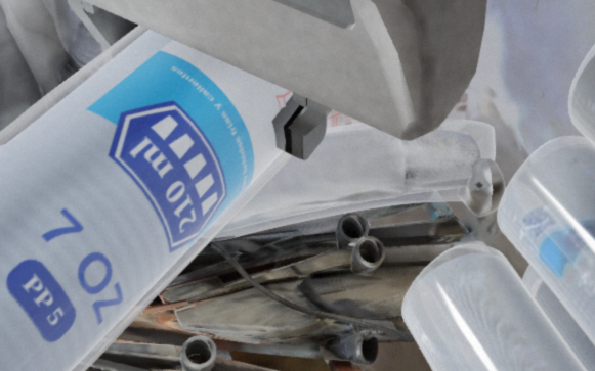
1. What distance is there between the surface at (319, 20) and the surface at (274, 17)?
1.7 centimetres
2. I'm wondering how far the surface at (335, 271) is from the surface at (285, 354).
9.0 centimetres
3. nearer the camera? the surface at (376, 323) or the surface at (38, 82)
the surface at (376, 323)
